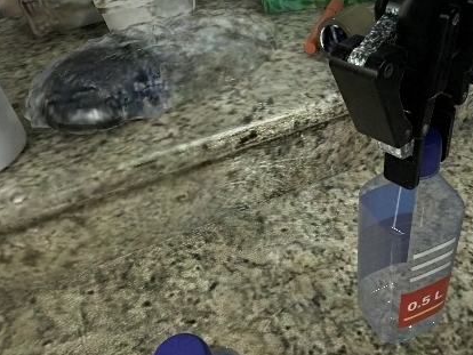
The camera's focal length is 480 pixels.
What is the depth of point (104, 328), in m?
0.463
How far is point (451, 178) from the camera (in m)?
0.584
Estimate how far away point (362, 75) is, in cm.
20.3
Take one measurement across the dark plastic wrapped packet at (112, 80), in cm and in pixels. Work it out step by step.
True span ≈ 30.5 cm
Opposite edges: (23, 112), (275, 23)
Span in pixels = √((275 - 23)² + (112 - 23)²) = 267 px
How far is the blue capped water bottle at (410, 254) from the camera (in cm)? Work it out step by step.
True span ≈ 7.1 cm
Opposite edges: (357, 254), (455, 255)
Span in pixels = √((455 - 357)² + (255 - 254)²) = 98 px
Distance = focal length · true span / span in pixels = 480 · 7.1 / 98 = 34.8 cm
